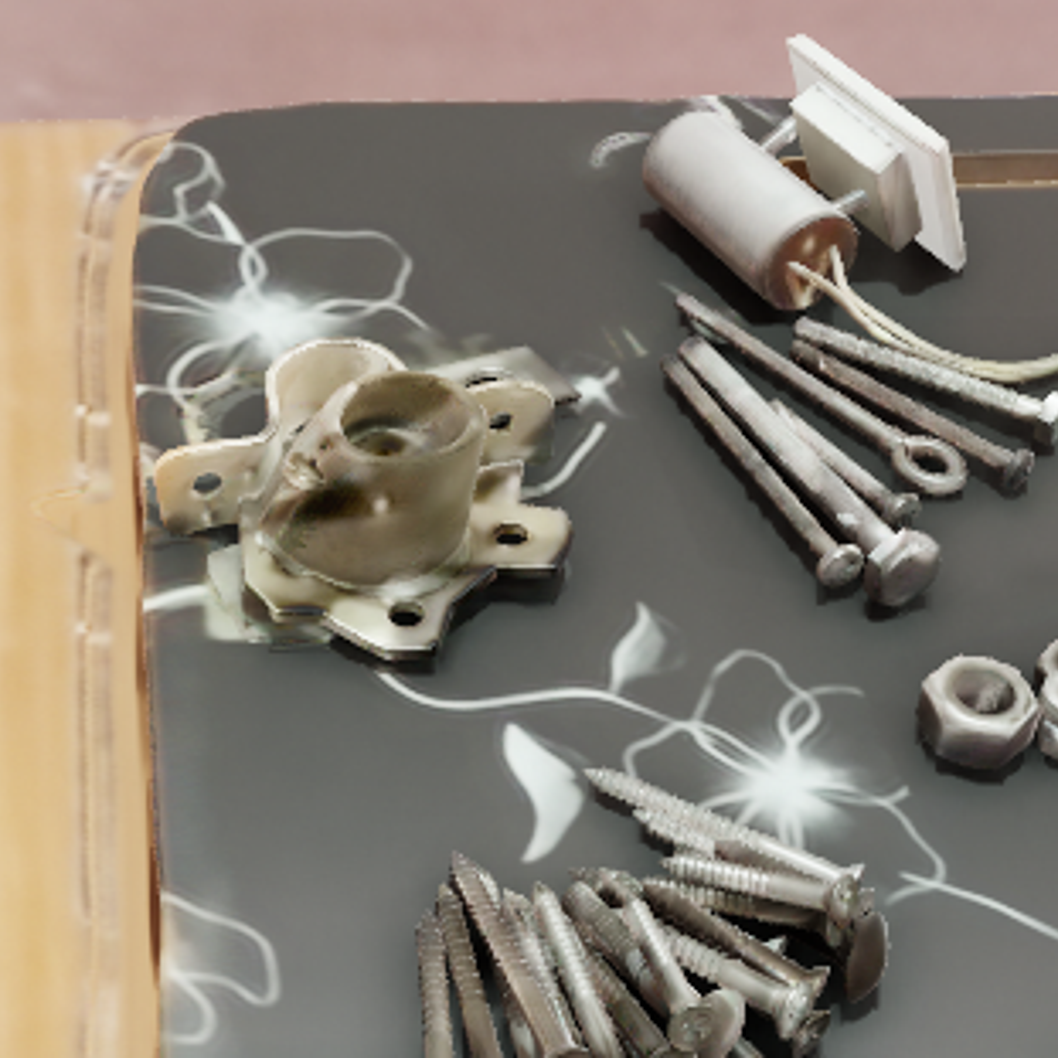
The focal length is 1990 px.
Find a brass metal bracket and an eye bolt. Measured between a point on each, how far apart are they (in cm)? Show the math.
Brass metal bracket: pixel (416, 443), depth: about 37.7 cm
Eye bolt: pixel (746, 345), depth: about 45.4 cm
Difference across the image: about 6.8 cm
Depth difference = 45.4 - 37.7 = 7.7 cm
Distance = sqrt(difference across the image^2 + depth difference^2) = sqrt(6.8^2 + 7.7^2) = 10.3 cm
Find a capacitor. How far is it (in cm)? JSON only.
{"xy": [767, 216], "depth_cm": 46.2}
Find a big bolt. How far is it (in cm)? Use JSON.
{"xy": [886, 569], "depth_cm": 38.4}
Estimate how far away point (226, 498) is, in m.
0.38
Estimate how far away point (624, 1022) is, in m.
0.29
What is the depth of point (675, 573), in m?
0.39
